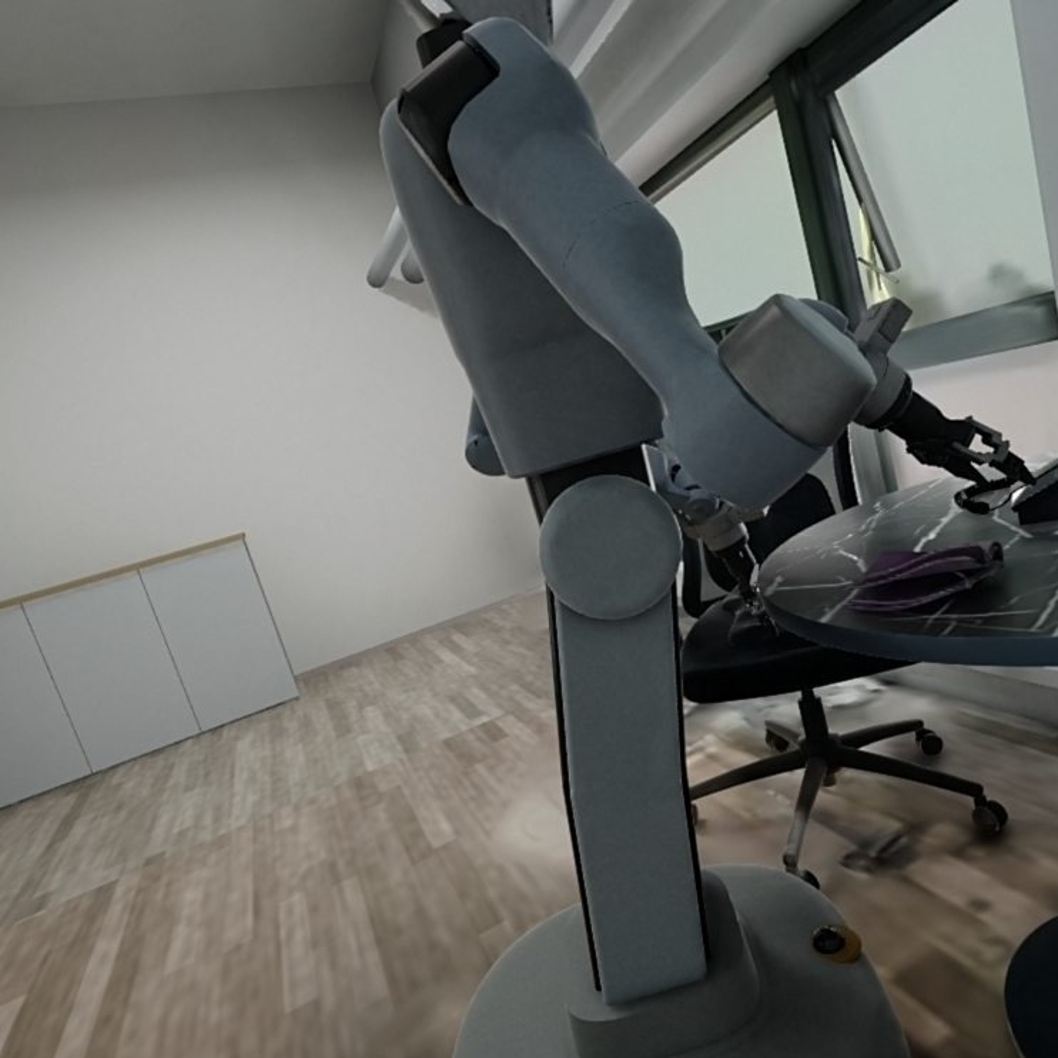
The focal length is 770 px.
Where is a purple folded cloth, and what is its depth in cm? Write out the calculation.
Location: (908, 591)
Opposite edges: (854, 584), (997, 569)
Size in the image = √((997 - 854)² + (584 - 569)²) = 144 px
True size ≈ 13.2 cm
Depth = focal length · true size / size in the image = 770 · 13.2 / 144 = 70.6 cm
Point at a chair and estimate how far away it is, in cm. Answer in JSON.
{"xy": [772, 675], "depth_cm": 137.2}
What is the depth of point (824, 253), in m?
2.32
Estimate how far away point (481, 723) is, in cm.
281.7
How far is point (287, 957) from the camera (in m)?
1.71
